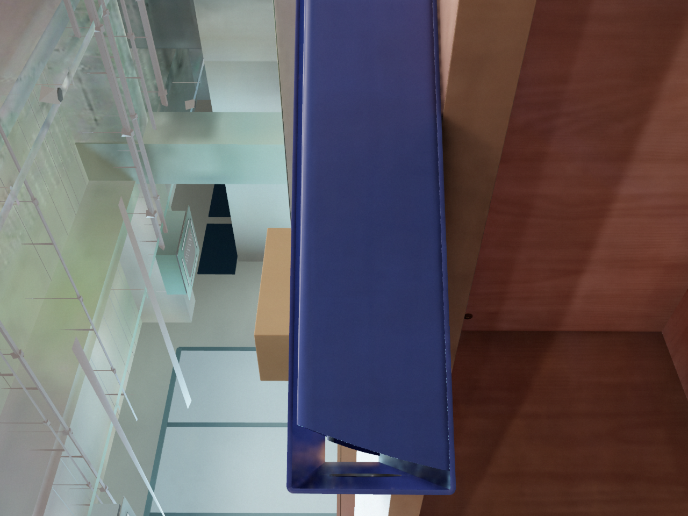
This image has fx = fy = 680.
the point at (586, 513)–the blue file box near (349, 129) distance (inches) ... 28.3
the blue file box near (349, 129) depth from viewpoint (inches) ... 6.8
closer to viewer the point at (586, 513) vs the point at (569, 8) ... point at (569, 8)
